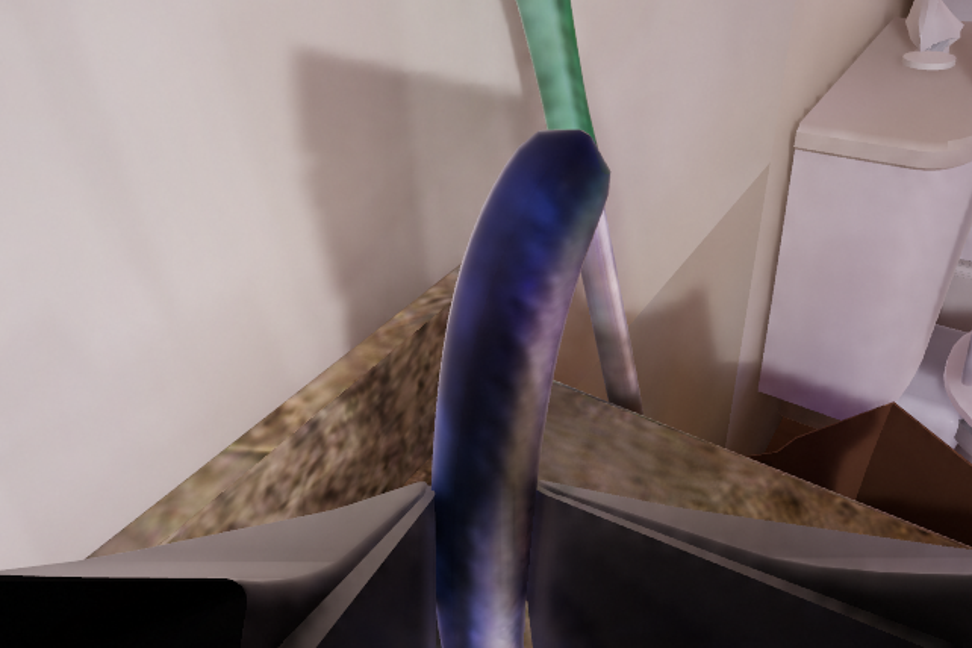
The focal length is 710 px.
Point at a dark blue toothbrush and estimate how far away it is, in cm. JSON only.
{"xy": [504, 391], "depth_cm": 6.5}
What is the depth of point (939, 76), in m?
0.90
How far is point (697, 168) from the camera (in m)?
0.62
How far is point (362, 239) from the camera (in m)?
0.30
